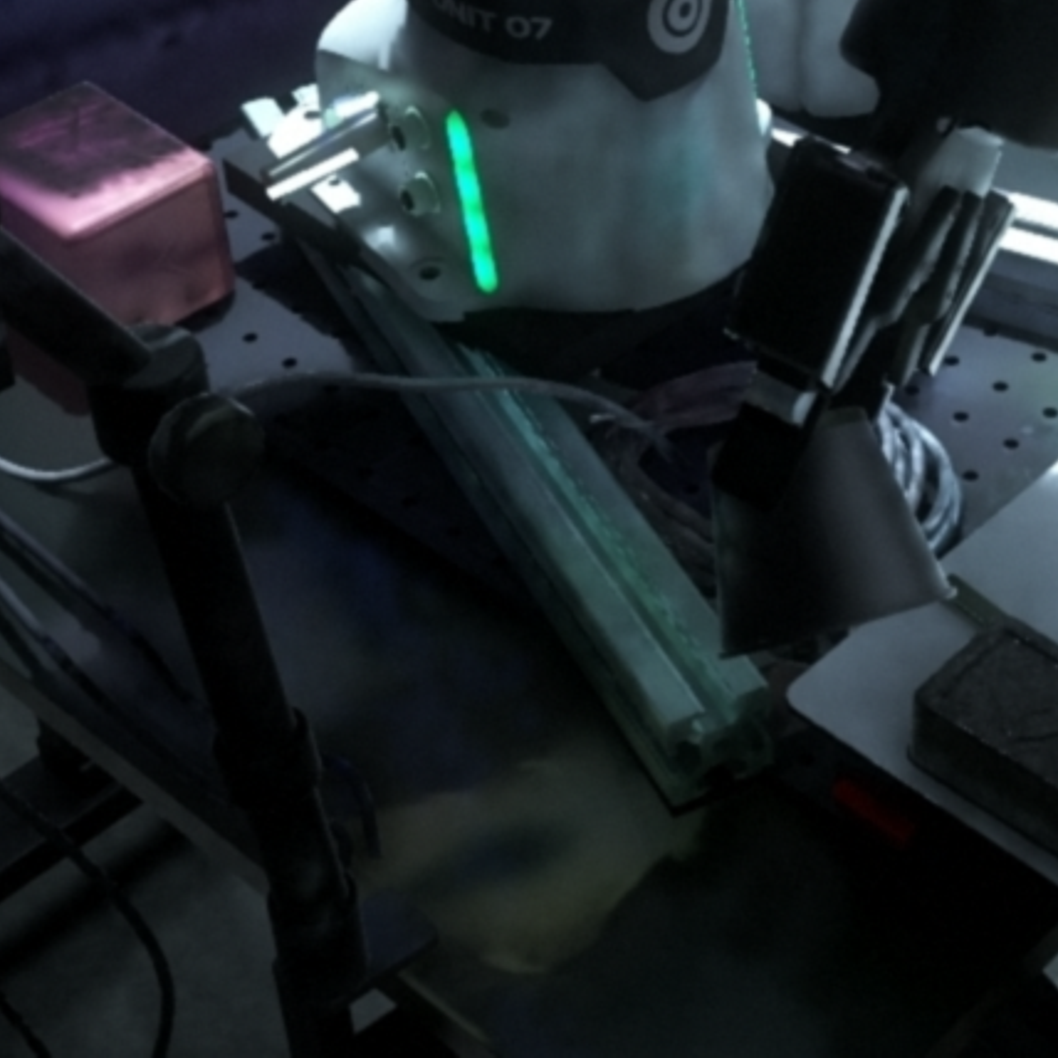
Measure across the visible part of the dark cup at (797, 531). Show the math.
Physical size ≈ 5.8 cm
Opposite edges: (714, 556), (907, 499)
Size in pixels = √((907 - 714)² + (556 - 499)²) = 201 px
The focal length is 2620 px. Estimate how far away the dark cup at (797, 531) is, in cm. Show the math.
Depth = focal length × physical size / size in pixels = 2620 × 5.8 / 201 = 75.6 cm
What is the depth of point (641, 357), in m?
1.07
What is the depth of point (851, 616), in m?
0.73
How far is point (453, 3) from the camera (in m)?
0.96
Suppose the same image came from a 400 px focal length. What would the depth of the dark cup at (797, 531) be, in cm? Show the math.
Depth = focal length × physical size / size in pixels = 400 × 5.8 / 201 = 11.5 cm
